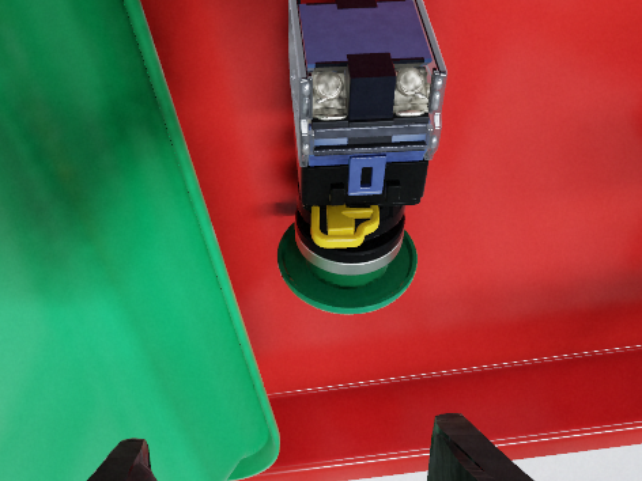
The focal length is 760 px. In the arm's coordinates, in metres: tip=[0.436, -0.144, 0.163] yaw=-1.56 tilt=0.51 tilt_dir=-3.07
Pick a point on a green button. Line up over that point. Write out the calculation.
Green button: at (343, 74)
Going straight down, the gripper lands at: (272, 86)
Gap right in the image ≈ 0.014 m
Gap up in the image ≈ 0.025 m
Image right, in the arm's axes = (cos(yaw), sin(yaw)) = (cos(-1.56), sin(-1.56)) = (0.011, -1.000)
Image up, in the arm's axes = (-sin(yaw), cos(yaw)) = (1.000, 0.011)
Move = gap right × image right + gap up × image up = 0.014 × (0.011, -1.000) + 0.025 × (1.000, 0.011) = (0.025, -0.014) m
Target = tip + move = (0.436, -0.144) + (0.025, -0.014) = (0.461, -0.158) m
Length of the move = √(0.025² + (-0.014)²) = 0.029 m
Lined up already (within 0.02 m)? 0.029 ≥ 0.02, so no
